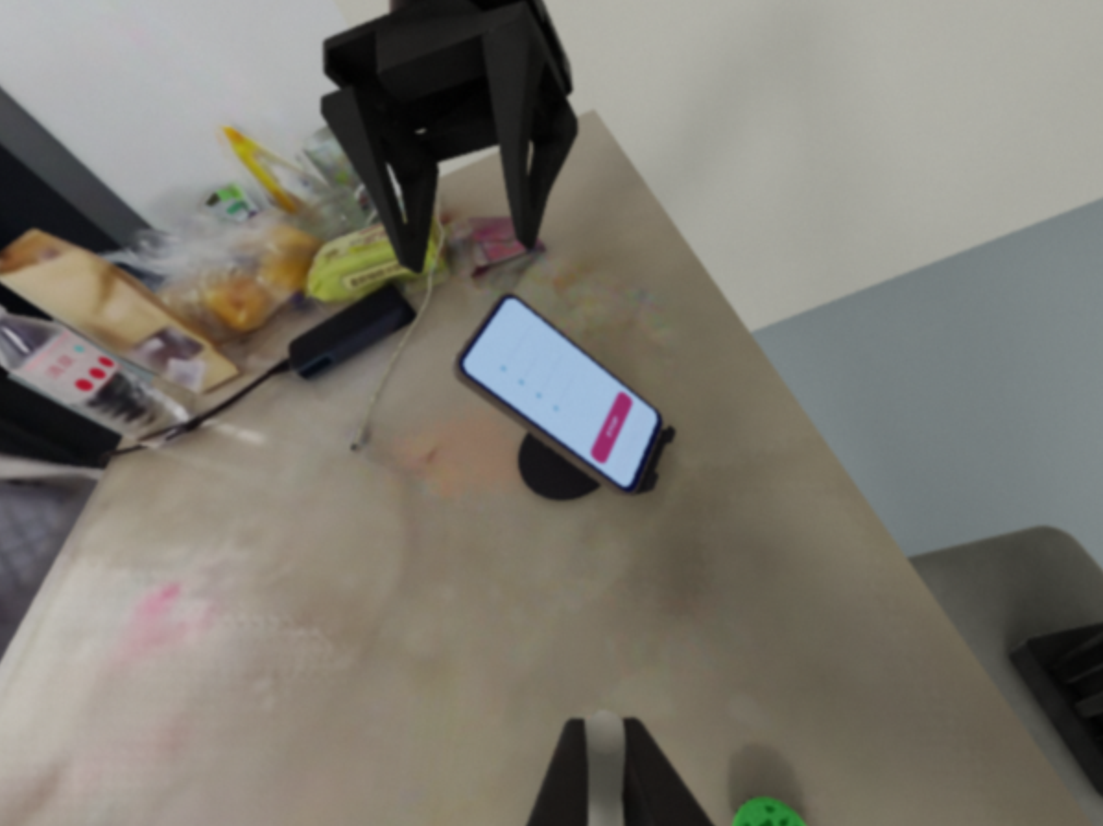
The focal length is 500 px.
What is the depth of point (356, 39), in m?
0.221
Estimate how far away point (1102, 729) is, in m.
0.563
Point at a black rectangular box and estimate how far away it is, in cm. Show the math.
Position in the image: (377, 318)
Edges: (276, 376), (405, 298)
Apparent size = sqrt((405 - 276)^2 + (376 - 298)^2) = 151 px
Actual size: about 19.9 cm
Distance = focal length * actual size / apparent size = 500 * 19.9 / 151 = 65.9 cm
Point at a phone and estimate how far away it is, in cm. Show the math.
Position in the image: (524, 375)
Edges: (474, 328), (650, 456)
Apparent size = sqrt((650 - 474)^2 + (456 - 328)^2) = 218 px
Actual size: about 16.8 cm
Distance = focal length * actual size / apparent size = 500 * 16.8 / 218 = 38.5 cm
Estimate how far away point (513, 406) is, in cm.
34.8
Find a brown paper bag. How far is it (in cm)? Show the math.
Position in the image: (85, 283)
Edges: (97, 344), (137, 278)
Apparent size = sqrt((137 - 97)^2 + (344 - 278)^2) = 77 px
Actual size: about 9.6 cm
Distance = focal length * actual size / apparent size = 500 * 9.6 / 77 = 62.3 cm
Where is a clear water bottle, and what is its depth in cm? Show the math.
Position in the image: (8, 340)
Edges: (67, 403), (98, 350)
Apparent size = sqrt((98 - 67)^2 + (403 - 350)^2) = 61 px
Actual size: about 6.8 cm
Distance = focal length * actual size / apparent size = 500 * 6.8 / 61 = 55.7 cm
